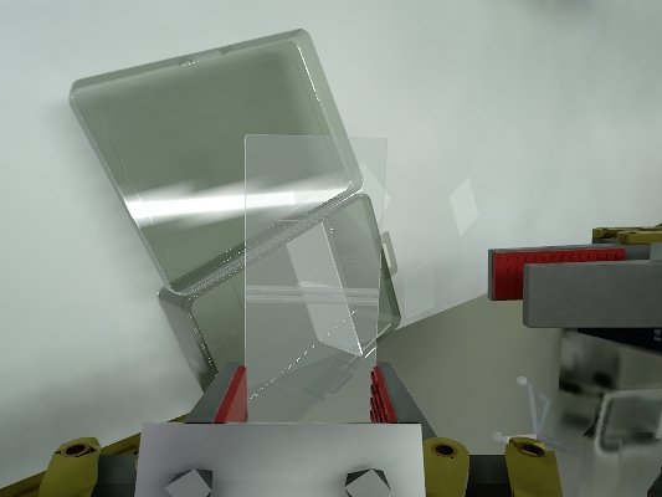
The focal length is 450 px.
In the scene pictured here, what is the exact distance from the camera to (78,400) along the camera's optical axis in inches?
9.64

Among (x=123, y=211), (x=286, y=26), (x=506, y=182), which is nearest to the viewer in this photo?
(x=123, y=211)

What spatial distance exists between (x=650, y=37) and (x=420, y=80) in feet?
3.075

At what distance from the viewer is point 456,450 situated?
4.06 inches

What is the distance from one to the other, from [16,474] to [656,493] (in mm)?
502

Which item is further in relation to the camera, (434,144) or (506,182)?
(506,182)

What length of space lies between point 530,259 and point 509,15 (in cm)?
49.0

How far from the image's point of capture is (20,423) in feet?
0.741

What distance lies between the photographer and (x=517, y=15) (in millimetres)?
578

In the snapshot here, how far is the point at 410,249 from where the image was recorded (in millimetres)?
454

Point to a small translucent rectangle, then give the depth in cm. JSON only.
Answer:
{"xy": [466, 206], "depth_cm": 52.2}

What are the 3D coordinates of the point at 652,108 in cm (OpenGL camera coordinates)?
(78.6, 34.2, -111.4)

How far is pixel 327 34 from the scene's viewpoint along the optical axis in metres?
0.354

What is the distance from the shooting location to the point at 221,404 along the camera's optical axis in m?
0.135

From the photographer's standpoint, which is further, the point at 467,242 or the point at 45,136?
the point at 467,242

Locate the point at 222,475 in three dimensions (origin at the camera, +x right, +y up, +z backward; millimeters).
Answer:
(-10, -21, -42)

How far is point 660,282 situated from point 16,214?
280mm

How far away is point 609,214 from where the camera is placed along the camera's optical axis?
927 millimetres
